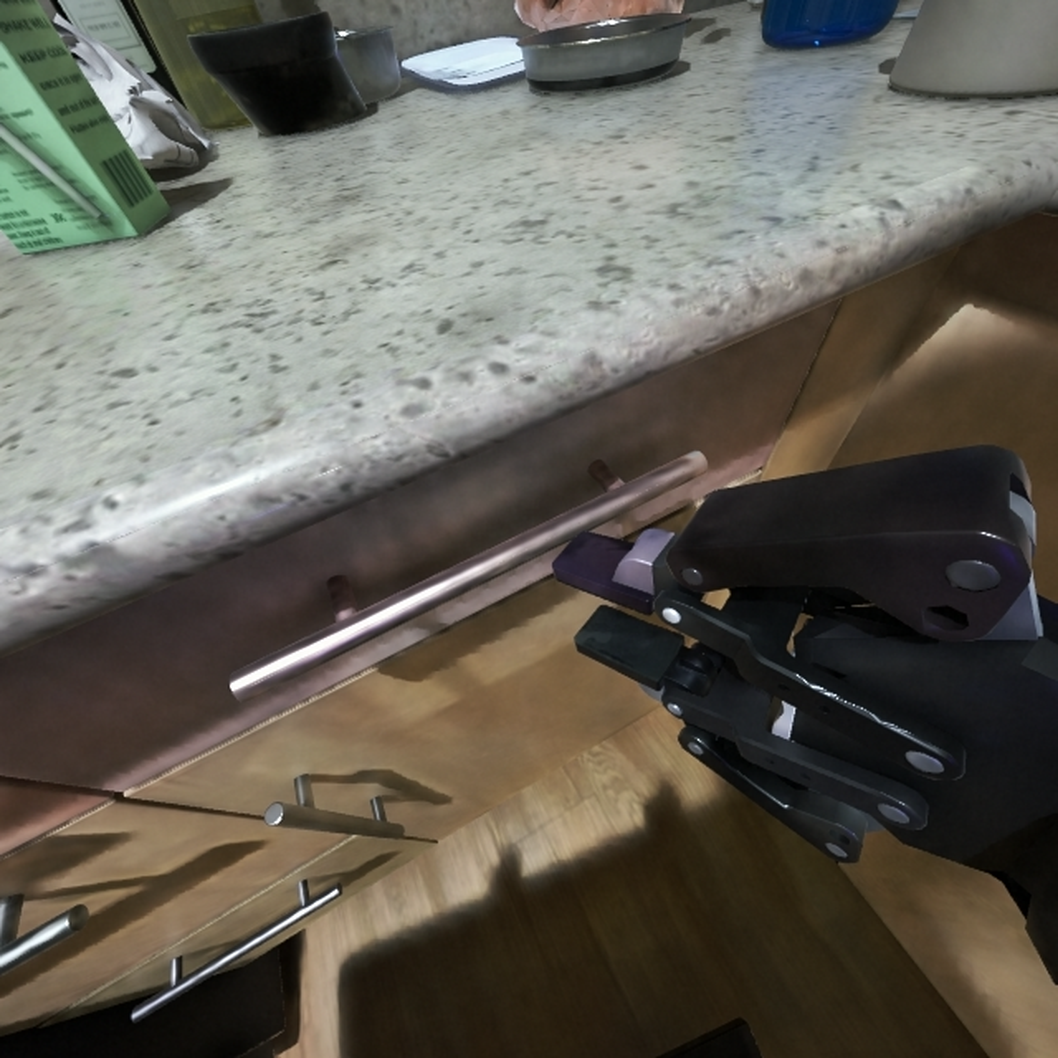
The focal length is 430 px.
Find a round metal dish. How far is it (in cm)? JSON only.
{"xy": [589, 55], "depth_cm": 30.2}
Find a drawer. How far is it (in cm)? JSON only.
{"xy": [266, 919], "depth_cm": 49.9}
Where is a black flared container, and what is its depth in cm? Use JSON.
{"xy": [275, 88], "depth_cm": 31.2}
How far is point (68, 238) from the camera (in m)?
0.216
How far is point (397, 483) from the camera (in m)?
0.116
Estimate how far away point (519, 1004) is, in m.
0.641
